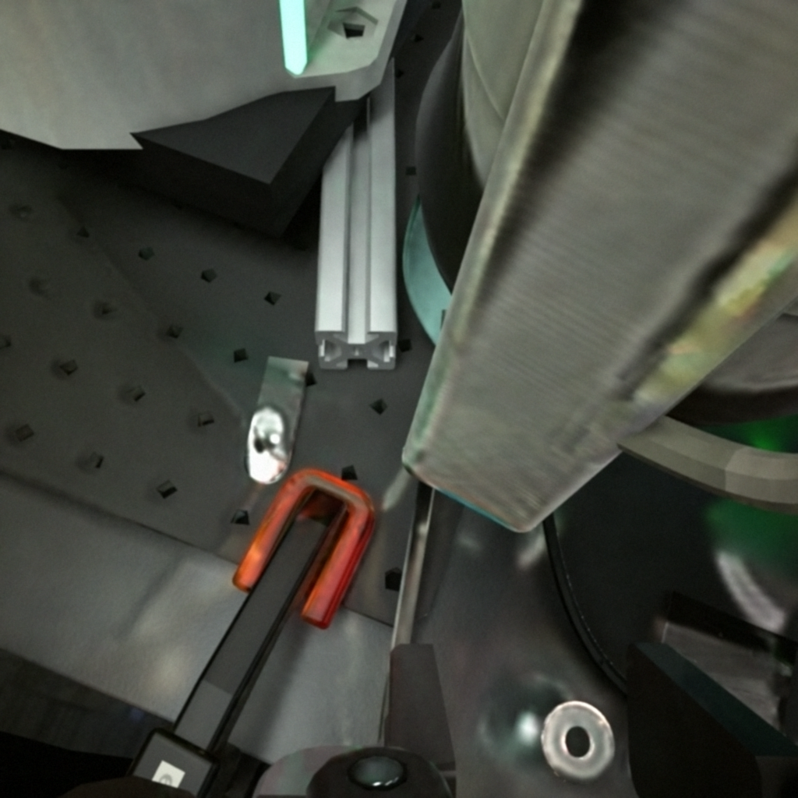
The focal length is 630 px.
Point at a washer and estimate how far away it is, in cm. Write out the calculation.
Location: (574, 714)
Opposite edges: (541, 743), (614, 743)
Size in pixels = 614 - 541 = 73 px
Physical size: about 2.1 cm
Distance = focal length * physical size / size in pixels = 630 * 2.1 / 73 = 18.1 cm
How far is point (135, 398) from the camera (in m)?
0.216
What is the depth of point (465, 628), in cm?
19.4
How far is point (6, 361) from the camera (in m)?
0.211
